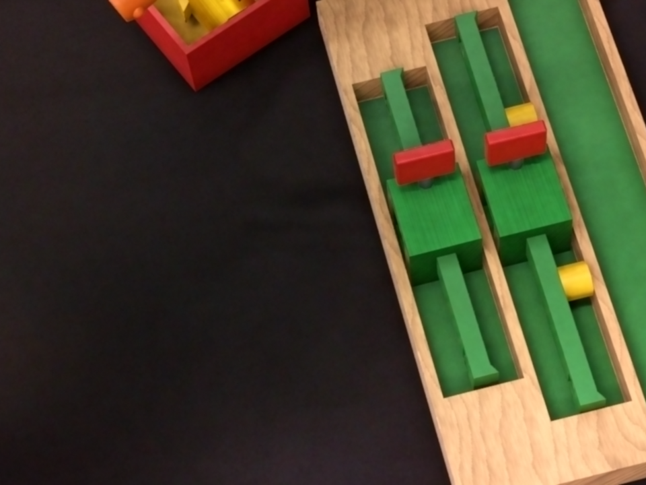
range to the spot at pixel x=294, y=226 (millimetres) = 833
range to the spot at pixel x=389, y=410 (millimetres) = 792
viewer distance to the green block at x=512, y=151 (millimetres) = 786
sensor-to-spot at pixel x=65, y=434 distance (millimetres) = 798
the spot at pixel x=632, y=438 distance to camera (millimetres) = 759
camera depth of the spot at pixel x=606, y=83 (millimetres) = 848
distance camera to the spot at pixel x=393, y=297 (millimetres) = 815
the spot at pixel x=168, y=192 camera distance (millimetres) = 845
